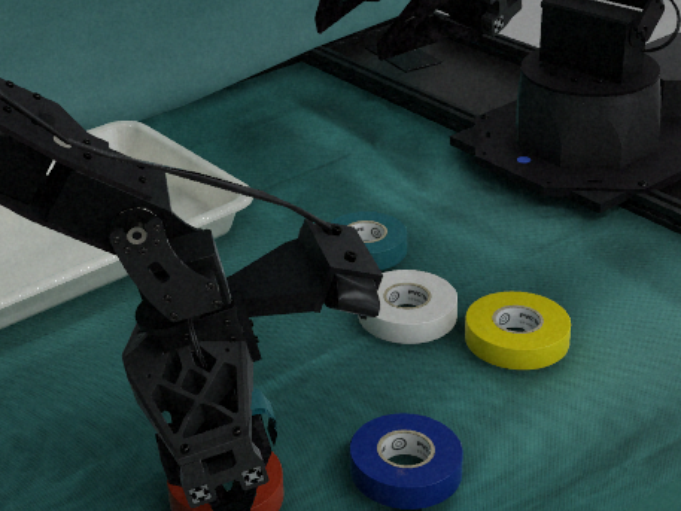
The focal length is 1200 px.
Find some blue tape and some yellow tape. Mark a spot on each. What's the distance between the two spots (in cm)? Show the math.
Blue tape: pixel (419, 440), depth ≈ 79.4 cm
Yellow tape: pixel (546, 349), depth ≈ 86.8 cm
Offset in the image plane ≈ 11.7 cm
Depth offset = 86.8 - 79.4 = 7.4 cm
Straight-line distance = sqrt(offset in the image plane^2 + depth offset^2) = sqrt(11.7^2 + 7.4^2) = 13.8 cm
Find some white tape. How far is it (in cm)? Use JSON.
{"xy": [429, 298], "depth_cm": 93.2}
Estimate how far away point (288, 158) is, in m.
1.205
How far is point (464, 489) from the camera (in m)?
0.775
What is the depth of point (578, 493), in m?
0.763
